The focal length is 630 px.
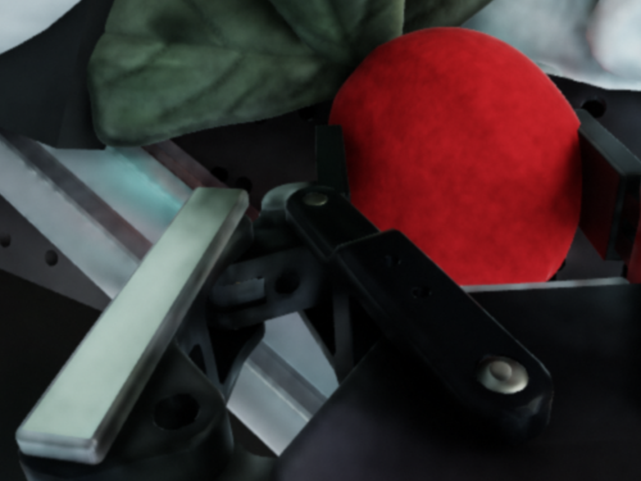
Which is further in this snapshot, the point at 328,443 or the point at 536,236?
the point at 536,236

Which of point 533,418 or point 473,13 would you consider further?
point 473,13

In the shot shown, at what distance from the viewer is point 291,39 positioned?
17.2cm

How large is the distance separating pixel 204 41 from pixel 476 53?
75mm

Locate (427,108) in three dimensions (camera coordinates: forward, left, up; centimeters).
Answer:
(14.3, -2.5, 3.1)

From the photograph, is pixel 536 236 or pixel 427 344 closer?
pixel 427 344

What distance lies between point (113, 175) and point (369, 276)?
121 millimetres

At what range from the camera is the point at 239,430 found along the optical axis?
24.3 cm

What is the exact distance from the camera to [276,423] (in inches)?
6.96

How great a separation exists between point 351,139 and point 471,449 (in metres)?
0.095

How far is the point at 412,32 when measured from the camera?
16.0 cm

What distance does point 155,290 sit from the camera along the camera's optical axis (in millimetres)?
93

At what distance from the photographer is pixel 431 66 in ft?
0.478

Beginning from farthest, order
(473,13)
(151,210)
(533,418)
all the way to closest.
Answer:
1. (151,210)
2. (473,13)
3. (533,418)

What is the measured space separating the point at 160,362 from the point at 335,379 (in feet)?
0.292

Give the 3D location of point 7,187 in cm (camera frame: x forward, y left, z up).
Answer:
(20.5, 10.2, 1.7)

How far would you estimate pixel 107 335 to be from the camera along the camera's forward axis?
86 millimetres

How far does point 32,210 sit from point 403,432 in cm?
16.4

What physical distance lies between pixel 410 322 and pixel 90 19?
0.426 feet

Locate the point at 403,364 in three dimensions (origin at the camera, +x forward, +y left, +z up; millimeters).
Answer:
(86, -11, -17)

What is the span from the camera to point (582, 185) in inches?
5.76

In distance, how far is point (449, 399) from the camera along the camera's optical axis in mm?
76

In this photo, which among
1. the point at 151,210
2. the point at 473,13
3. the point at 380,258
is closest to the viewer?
the point at 380,258
